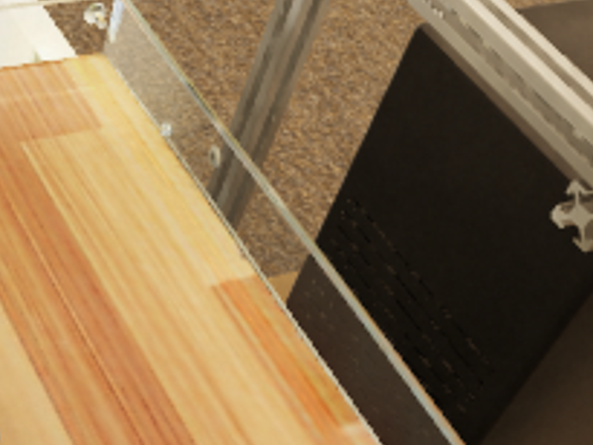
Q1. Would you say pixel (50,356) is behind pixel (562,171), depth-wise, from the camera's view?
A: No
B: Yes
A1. A: No

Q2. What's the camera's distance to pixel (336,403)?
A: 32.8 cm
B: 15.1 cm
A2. A: 32.8 cm

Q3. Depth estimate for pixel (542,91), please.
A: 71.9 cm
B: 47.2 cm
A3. B: 47.2 cm

